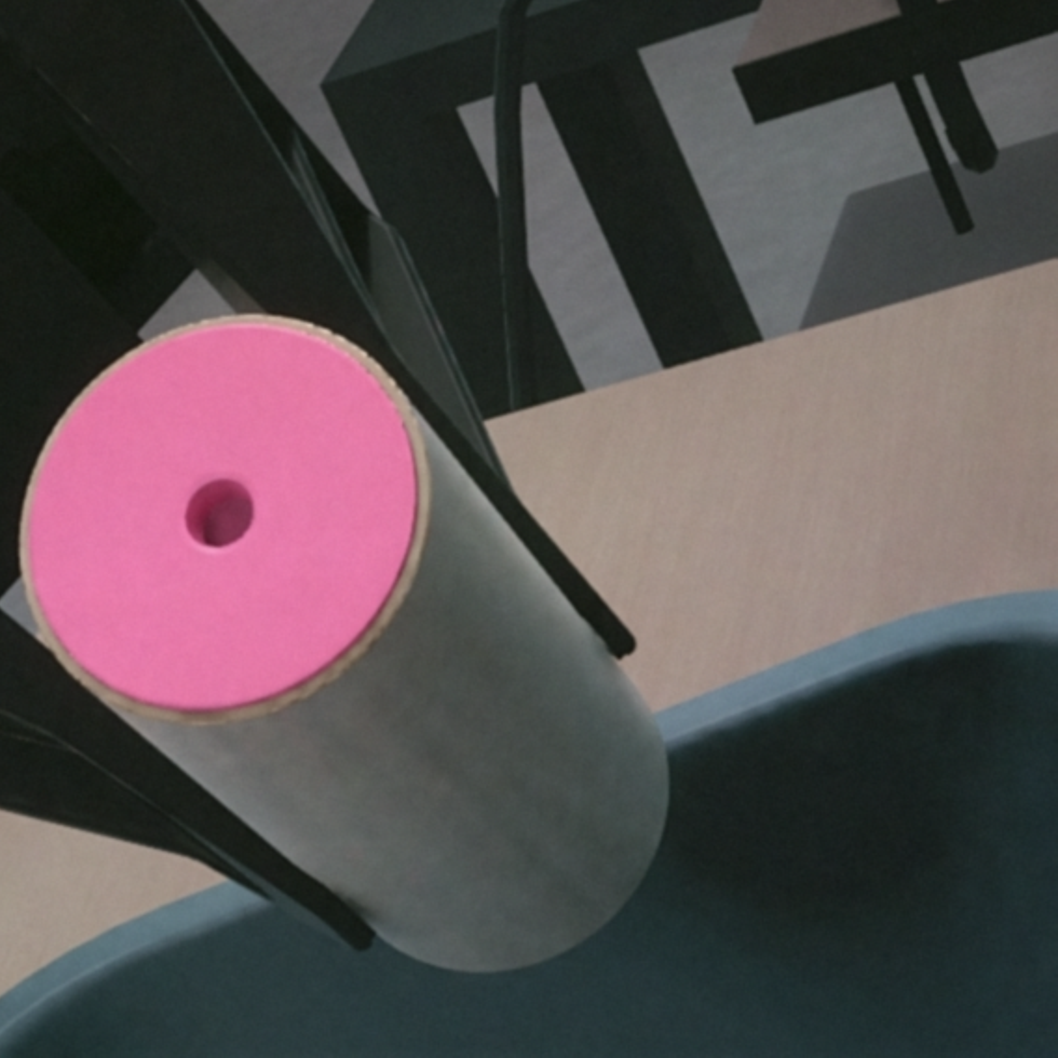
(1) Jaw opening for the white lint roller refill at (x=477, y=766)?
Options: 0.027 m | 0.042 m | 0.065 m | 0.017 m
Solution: 0.042 m
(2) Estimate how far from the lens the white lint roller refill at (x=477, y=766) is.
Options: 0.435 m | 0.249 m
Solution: 0.435 m
